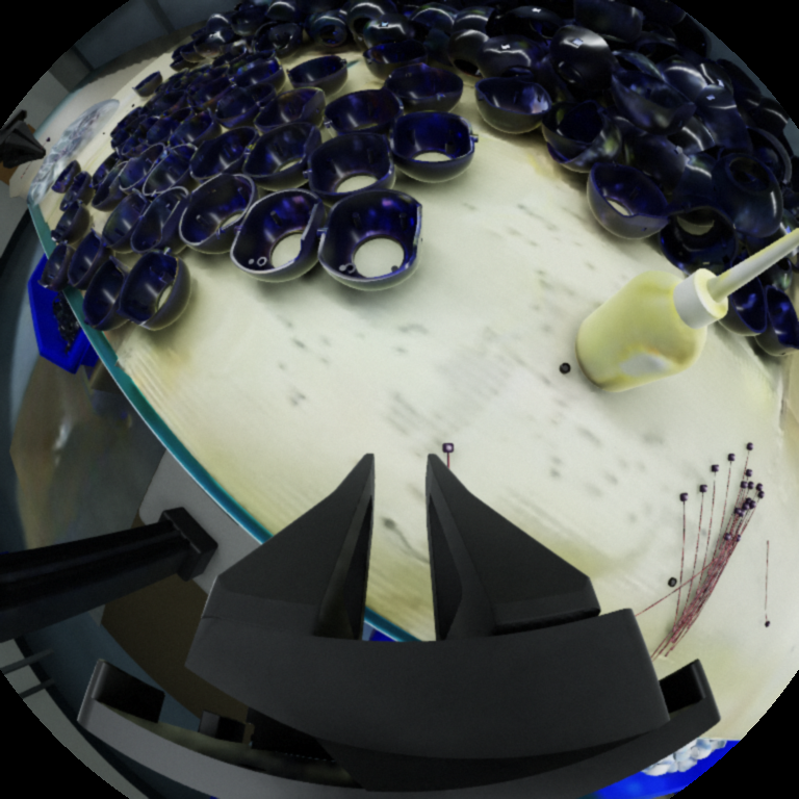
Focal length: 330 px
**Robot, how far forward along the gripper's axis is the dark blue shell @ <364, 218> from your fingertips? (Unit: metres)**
0.135 m.

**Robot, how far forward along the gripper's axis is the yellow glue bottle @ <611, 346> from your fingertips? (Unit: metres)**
0.041 m.

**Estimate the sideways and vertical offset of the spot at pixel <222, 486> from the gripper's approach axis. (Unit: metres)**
Left: 0.116 m and down: 0.064 m.

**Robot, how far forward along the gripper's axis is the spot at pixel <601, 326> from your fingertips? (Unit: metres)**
0.051 m.

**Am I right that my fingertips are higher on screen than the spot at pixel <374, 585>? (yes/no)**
Yes.

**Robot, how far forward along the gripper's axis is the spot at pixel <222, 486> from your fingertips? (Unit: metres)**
0.046 m.

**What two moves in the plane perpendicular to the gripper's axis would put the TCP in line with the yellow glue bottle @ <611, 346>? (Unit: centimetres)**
Right: 10.1 cm and up: 3.4 cm.

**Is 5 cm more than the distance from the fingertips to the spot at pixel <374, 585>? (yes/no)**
No.

